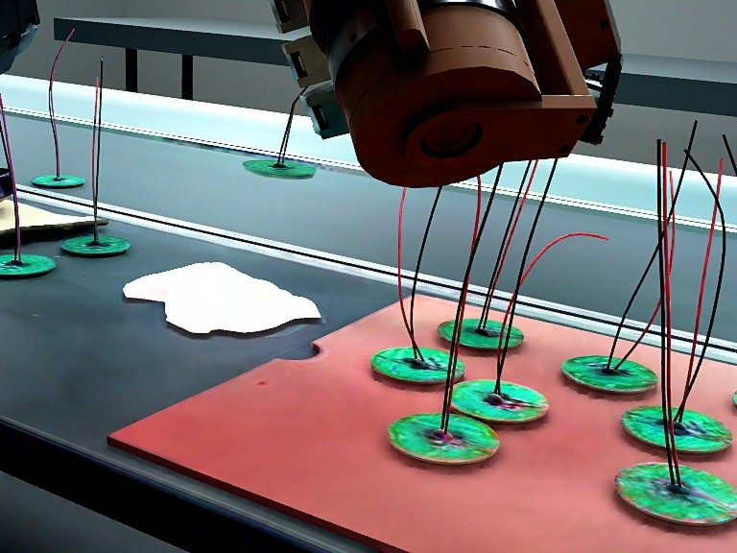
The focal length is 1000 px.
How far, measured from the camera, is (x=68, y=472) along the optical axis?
1.686 ft

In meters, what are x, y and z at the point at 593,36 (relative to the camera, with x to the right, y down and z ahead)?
(0.133, -0.142, 0.589)

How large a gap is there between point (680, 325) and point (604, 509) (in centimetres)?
33.3

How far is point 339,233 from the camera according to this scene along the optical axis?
3.245ft

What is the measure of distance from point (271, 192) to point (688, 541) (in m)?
0.790

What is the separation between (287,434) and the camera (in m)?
0.528

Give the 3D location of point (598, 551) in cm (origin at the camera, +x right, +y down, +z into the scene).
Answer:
(10.0, 11.9, 43.3)

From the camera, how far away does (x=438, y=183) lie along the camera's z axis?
40.9 centimetres

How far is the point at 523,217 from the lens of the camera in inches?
43.53

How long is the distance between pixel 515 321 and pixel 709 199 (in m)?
0.620

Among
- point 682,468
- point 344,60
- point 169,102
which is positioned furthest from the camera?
point 169,102

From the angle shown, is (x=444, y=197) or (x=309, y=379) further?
(x=444, y=197)

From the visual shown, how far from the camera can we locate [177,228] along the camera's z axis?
0.944 m

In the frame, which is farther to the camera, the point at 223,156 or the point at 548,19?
the point at 223,156

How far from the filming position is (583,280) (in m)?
0.874

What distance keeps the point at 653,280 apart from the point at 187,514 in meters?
0.546

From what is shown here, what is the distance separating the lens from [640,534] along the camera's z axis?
449mm

